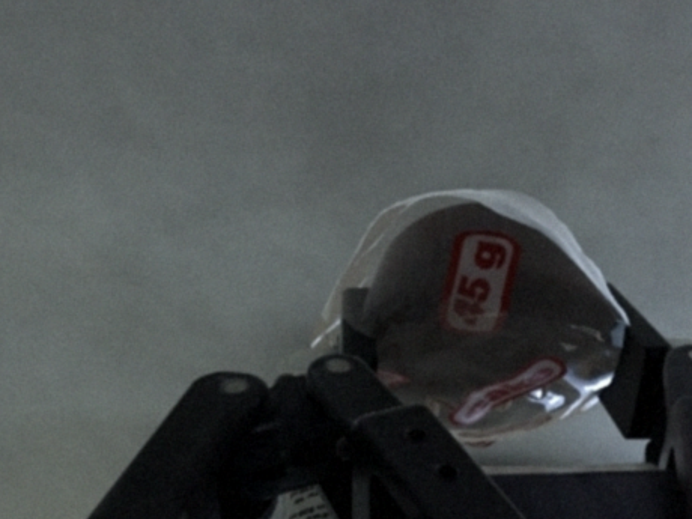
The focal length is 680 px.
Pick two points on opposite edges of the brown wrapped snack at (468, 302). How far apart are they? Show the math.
Real span ≈ 6.2 cm
Opposite edges: (364, 236), (604, 388)
Apparent span = √((604 − 364)² + (388 − 236)²) = 284 px
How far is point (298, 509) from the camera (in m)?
0.227
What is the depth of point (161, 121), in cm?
17.6
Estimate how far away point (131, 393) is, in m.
0.286
